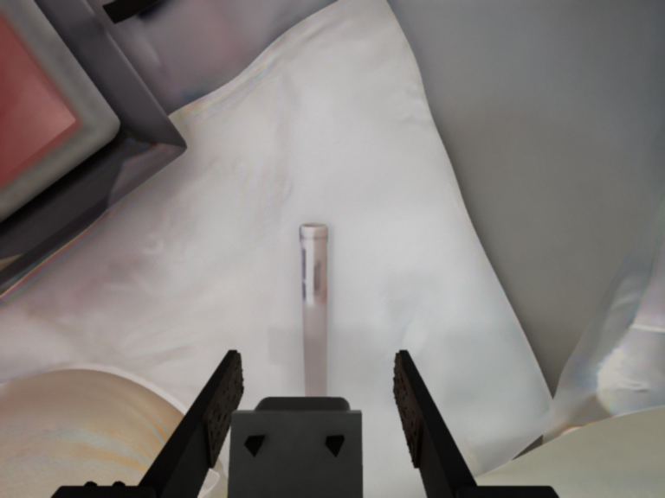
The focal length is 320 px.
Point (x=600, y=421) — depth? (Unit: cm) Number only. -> 21.7
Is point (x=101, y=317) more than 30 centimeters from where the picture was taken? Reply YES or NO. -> NO
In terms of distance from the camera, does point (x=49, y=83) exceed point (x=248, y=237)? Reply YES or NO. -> NO
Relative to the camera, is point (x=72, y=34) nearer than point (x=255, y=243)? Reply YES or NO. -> YES
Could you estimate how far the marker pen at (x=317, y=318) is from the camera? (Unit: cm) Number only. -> 18.2
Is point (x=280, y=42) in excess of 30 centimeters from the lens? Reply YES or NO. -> NO
